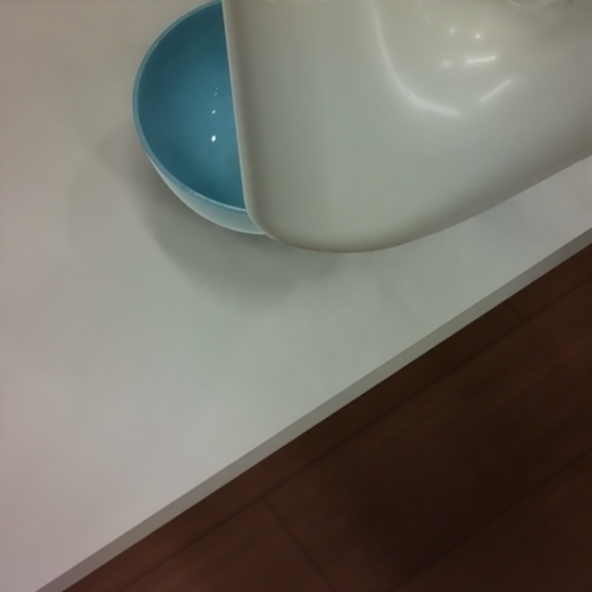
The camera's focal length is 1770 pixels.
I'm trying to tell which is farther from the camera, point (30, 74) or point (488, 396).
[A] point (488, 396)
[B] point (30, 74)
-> A
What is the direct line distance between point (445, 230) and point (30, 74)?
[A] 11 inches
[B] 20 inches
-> A
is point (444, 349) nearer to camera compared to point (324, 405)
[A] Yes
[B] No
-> B
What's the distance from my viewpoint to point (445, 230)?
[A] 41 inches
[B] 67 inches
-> A
